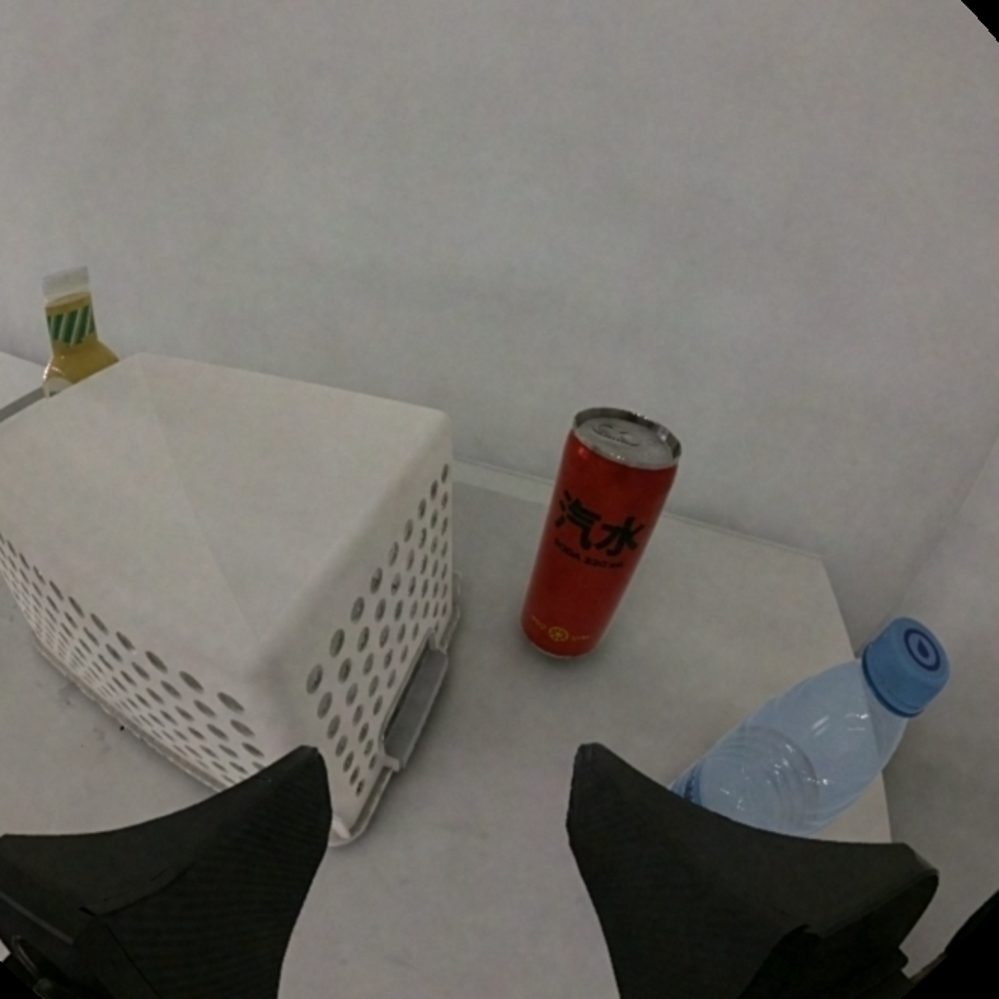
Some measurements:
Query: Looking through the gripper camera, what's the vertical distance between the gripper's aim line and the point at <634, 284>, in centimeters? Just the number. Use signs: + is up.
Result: 21.9
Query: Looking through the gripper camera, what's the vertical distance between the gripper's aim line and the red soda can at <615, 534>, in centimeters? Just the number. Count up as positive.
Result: 4.2
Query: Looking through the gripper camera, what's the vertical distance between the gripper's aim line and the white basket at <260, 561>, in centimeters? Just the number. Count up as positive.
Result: 4.3
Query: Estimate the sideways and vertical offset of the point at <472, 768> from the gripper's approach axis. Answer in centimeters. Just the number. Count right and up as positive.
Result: 0.5, -8.2
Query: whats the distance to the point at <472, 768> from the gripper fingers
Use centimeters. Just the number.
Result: 15.5
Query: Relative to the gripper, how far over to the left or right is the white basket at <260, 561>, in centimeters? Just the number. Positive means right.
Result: -5.6
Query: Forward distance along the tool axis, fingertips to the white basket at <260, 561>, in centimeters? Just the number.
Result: 4.4
